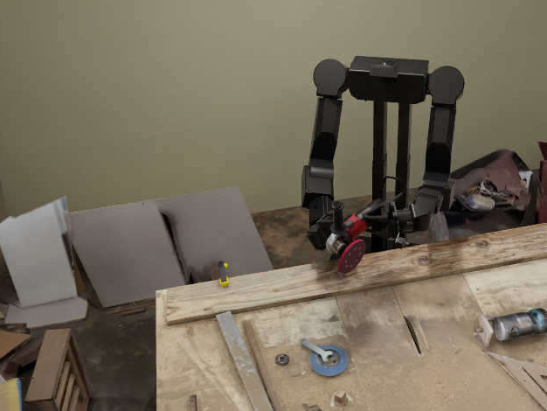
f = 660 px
Measured from the camera, the closer of the blue flap disc at column 315, row 358 and the point at column 360, row 134 is the blue flap disc at column 315, row 358.
Of the grey speed square at column 532, row 390 and the white board at column 47, row 254, the lower depth value goes to the grey speed square.
From the viewpoint of this photo, the point at column 415, row 72 is 2.2 metres away.
The depth of the point at column 146, row 288 is 3.4 metres.
The photo places the point at column 388, row 306 at a depth of 2.0 metres.
